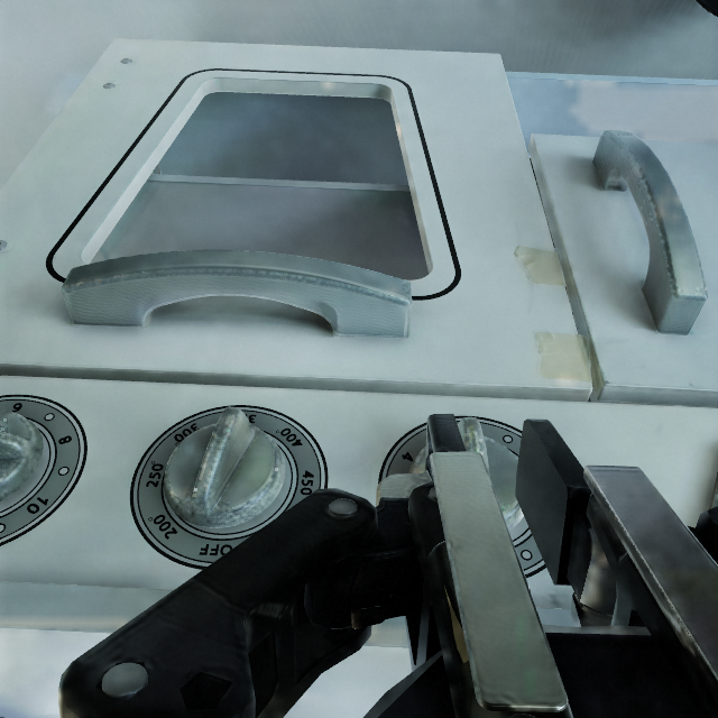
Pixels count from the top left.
(1) How much should the hand move in the plane normal to the approach direction to point right at the point at column 494, row 178? Roughly is fine. Don't use digits.
Solution: Right by three centimetres; up by six centimetres.
(2) Along the tool's pointing axis, how far past the tip is the point at column 113, row 267? Roughly is fine. Don't use digits.
Solution: Eight centimetres.
(3) in gripper-cam coordinates, is the point at column 113, row 267 an up move or a down move?
Solution: Up.
(4) Compared with the jaws, is the point at column 113, row 267 on the left or the right?
Solution: Left.
(5) How far is the point at column 496, row 438 from the end of the gripper fingers? Roughly is fine. Don't use digits.
Solution: Five centimetres.
